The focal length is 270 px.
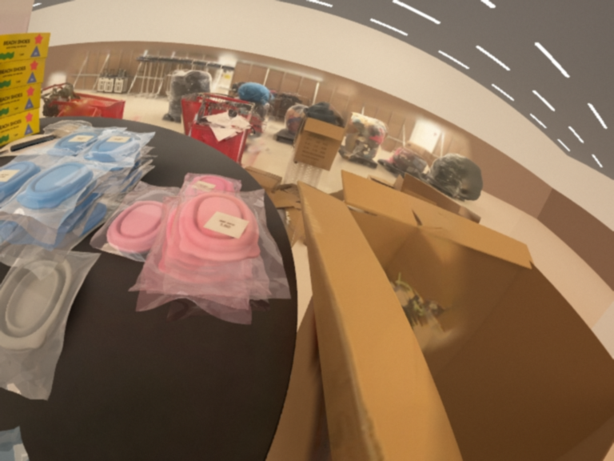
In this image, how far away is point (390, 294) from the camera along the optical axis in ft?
1.051

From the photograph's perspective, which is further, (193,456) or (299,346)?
(299,346)

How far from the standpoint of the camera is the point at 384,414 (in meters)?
0.160

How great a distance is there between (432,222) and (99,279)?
68.2 cm

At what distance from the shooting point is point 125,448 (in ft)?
0.393

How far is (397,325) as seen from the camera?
0.883 ft

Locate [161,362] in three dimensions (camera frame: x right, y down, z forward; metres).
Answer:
(-0.133, 0.120, 0.198)

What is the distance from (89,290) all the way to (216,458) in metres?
0.221

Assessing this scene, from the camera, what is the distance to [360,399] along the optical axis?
0.535ft

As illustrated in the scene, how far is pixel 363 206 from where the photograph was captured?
573 mm

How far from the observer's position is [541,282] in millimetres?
629

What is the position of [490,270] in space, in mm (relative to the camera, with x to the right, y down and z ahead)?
(583, 126, 705)

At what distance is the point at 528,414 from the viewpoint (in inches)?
19.69

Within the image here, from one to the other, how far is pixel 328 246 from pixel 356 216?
0.251m

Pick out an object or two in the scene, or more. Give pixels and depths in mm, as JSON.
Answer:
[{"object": "stacked pink container", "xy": [239, 262], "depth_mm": 249}, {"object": "stacked blue container", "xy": [58, 194], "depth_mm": 231}]

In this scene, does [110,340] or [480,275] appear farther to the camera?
[480,275]

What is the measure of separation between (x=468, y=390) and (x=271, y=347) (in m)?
0.993
